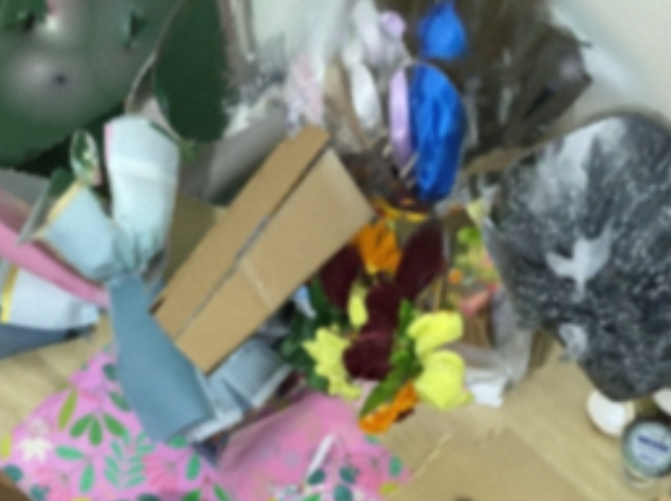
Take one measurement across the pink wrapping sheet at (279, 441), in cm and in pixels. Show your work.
Physical span ≈ 8.3 cm
Endpoints: (263, 420), (302, 473)
Span in the image = √((302 - 263)² + (473 - 420)²) = 66 px
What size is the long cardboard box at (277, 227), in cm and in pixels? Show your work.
Physical span ≈ 27.4 cm
Endpoints: (167, 338), (341, 164)
Span in the image = √((341 - 167)² + (338 - 164)²) = 246 px
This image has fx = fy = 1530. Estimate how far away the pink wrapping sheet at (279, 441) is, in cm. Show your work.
Depth = focal length · physical span / span in the image = 1530 · 8.3 / 66 = 192.4 cm
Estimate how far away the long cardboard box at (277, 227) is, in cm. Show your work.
Depth = focal length · physical span / span in the image = 1530 · 27.4 / 246 = 170.4 cm
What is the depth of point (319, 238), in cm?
170.6
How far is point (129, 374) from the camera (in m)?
1.751
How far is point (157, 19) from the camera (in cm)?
200.9
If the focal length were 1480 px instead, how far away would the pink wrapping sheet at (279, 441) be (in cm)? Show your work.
Depth = focal length · physical span / span in the image = 1480 · 8.3 / 66 = 186.1 cm
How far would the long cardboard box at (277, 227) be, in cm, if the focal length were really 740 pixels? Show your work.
Depth = focal length · physical span / span in the image = 740 · 27.4 / 246 = 82.4 cm
